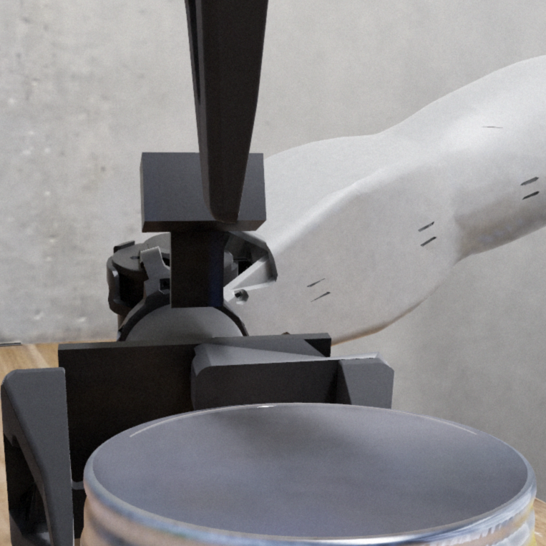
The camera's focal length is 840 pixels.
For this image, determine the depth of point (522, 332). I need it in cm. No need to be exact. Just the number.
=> 119
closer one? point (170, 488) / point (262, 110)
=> point (170, 488)
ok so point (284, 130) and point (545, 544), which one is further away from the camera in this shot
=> point (284, 130)
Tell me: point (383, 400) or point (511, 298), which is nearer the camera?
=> point (383, 400)
